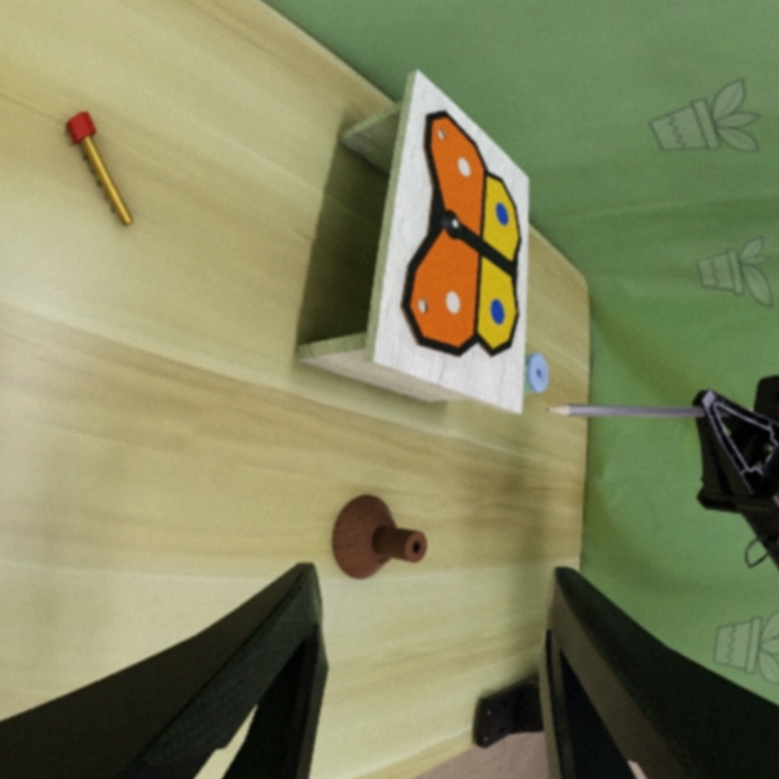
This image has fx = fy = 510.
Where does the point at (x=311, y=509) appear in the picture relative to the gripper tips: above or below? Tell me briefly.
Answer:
The point at (x=311, y=509) appears above the gripper tips in the picture.
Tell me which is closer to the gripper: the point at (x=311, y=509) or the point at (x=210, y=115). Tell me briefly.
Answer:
Should be the point at (x=311, y=509).
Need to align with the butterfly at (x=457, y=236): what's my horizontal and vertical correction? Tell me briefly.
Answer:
1.3 centimeters right and 3.9 centimeters up.
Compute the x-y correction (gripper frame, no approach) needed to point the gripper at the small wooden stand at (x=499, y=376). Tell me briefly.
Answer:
Shift 4.8 centimeters right and 7.5 centimeters down.
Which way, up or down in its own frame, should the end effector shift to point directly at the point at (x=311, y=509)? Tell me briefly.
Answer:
It's down.
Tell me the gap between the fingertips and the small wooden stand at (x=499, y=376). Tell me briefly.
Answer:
33.8 centimeters, roughly.
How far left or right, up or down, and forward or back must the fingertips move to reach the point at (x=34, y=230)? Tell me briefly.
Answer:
It's 24.0 centimeters left, 7.3 centimeters up and 16.9 centimeters forward.
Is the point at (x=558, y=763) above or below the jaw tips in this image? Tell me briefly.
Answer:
The point at (x=558, y=763) appears below the jaw tips in the image.
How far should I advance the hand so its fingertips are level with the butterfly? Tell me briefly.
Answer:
Something like 32.7 centimeters.
